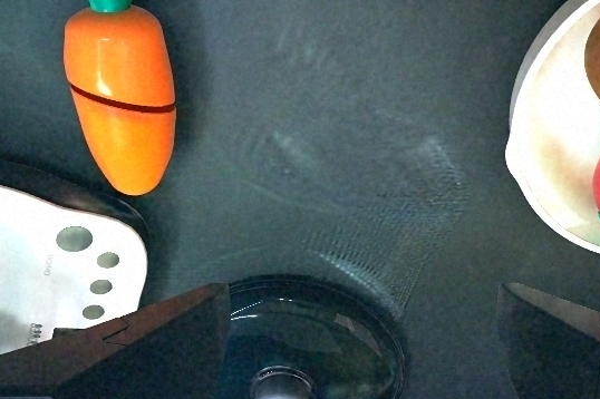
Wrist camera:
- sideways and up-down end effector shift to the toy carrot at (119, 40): Left by 7.8 centimetres; up by 4.0 centimetres.
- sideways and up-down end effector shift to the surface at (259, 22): Left by 3.7 centimetres; up by 4.0 centimetres.
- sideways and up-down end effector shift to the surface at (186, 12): Left by 6.3 centimetres; up by 4.4 centimetres.
